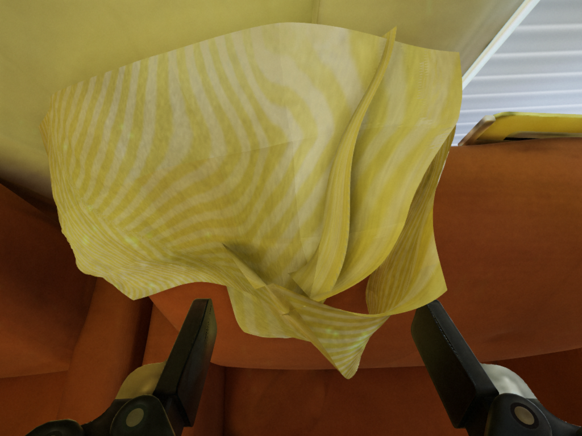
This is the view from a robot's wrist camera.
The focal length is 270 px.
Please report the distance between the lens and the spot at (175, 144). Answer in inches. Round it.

5 inches

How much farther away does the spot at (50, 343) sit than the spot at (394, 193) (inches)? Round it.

10 inches

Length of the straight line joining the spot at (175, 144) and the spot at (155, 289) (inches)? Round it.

5 inches

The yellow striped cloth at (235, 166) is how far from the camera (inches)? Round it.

5 inches

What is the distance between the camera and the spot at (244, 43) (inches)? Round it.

4 inches

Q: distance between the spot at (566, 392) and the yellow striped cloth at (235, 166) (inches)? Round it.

24 inches

